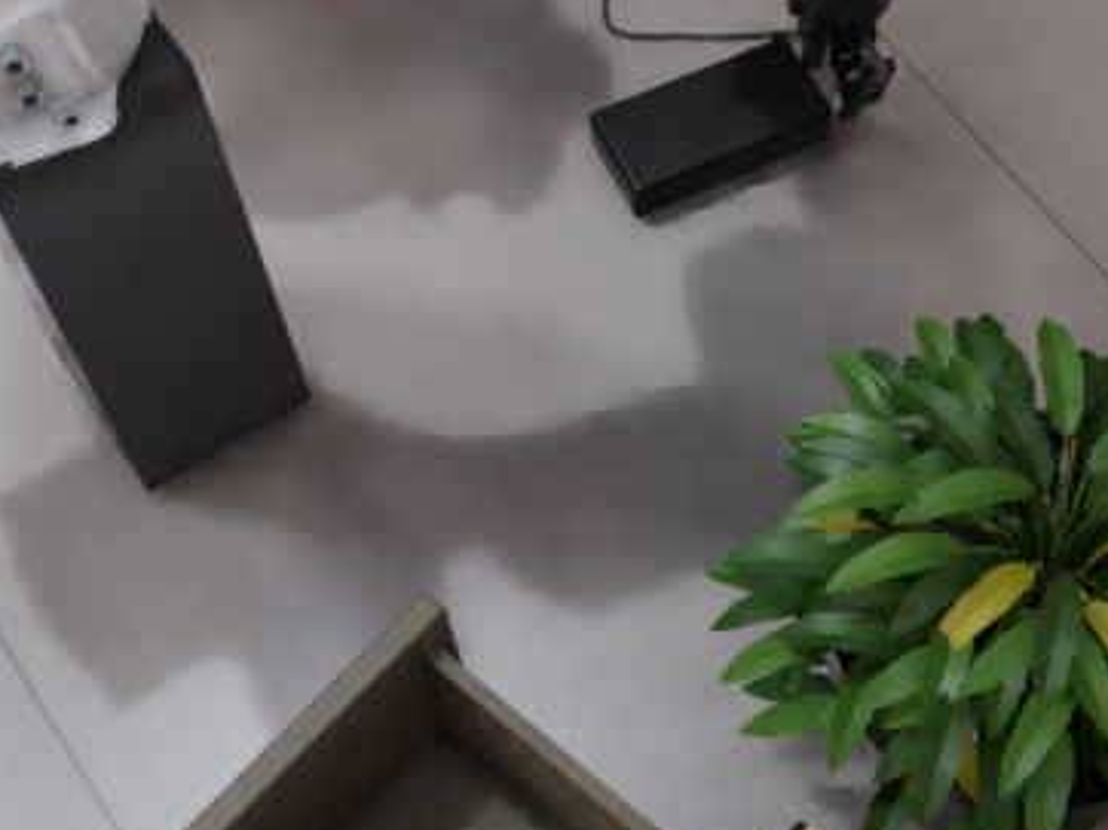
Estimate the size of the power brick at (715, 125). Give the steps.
Real span ≈ 18.3 cm
Endpoints: (608, 168), (816, 85)
Apparent span = sqrt((816 - 608)^2 + (168 - 85)^2) = 224 px
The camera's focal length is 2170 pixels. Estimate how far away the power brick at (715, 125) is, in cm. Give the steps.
Depth = focal length * real span / apparent span = 2170 * 18.3 / 224 = 177.3 cm
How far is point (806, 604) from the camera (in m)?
1.315
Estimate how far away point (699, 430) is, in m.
1.654
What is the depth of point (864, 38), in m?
1.679
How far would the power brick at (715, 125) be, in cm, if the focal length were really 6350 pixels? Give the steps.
Depth = focal length * real span / apparent span = 6350 * 18.3 / 224 = 518.8 cm
